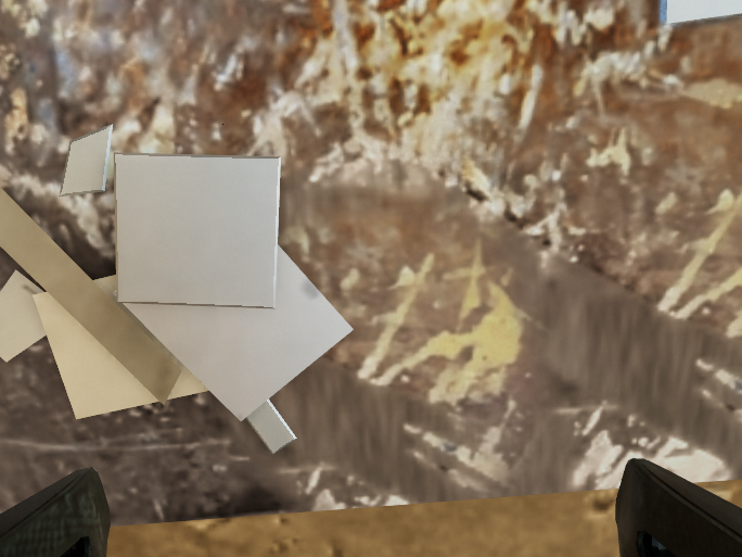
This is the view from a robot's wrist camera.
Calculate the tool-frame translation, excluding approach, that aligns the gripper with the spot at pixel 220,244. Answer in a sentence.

To center the spot at pixel 220,244 on the tool axis, the gripper moves 6.3 centimetres to the left and 1.1 centimetres down.

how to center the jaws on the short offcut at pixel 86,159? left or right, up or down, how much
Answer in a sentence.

Jog 12.8 centimetres to the left and 2.7 centimetres up.

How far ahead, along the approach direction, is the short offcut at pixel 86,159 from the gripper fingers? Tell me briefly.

Something like 18.9 centimetres.

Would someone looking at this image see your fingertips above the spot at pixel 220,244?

No.

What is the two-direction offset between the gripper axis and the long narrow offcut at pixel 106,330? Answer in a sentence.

Aligning the claw with the long narrow offcut at pixel 106,330 in gripper coordinates takes 12.5 centimetres to the left and 5.6 centimetres down.

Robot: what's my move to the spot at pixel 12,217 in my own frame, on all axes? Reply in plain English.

16.4 centimetres to the left, 0.1 centimetres up and 17.8 centimetres forward in the hand's frame.

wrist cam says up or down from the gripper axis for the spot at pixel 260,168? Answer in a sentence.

It's up.

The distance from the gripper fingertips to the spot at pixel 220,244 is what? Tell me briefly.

About 18.5 centimetres.

